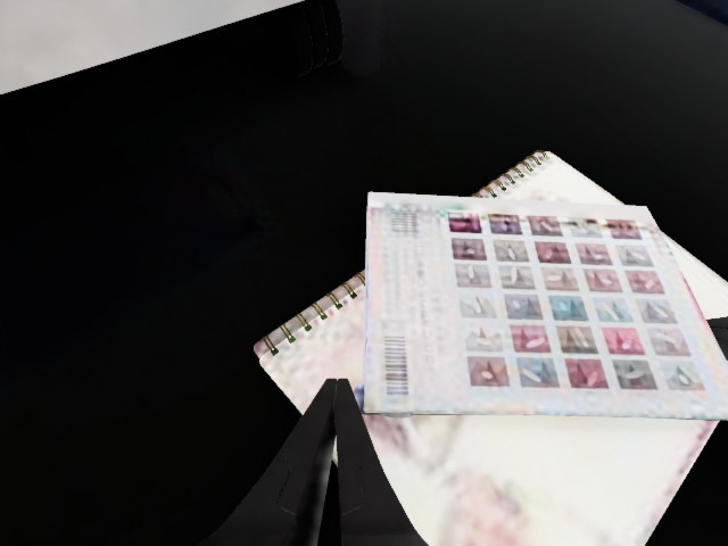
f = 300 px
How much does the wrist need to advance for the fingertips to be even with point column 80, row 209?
Looks like 7.8 centimeters.
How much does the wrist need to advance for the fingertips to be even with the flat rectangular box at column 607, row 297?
Looks like 2.6 centimeters.
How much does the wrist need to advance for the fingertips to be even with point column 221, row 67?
Looks like 18.8 centimeters.
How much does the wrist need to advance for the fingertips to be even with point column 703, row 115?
Looks like 17.9 centimeters.
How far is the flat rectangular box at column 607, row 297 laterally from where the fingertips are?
11.7 centimeters to the right, approximately.
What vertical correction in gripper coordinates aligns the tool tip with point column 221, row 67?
It's 12.8 centimeters up.
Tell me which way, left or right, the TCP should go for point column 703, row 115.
right
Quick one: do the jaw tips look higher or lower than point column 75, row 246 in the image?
In the image, the jaw tips appear lower than point column 75, row 246.
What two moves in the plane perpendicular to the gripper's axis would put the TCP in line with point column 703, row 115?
The gripper should go 27.4 centimeters to the right and 9.6 centimeters up.
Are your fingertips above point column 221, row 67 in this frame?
No.
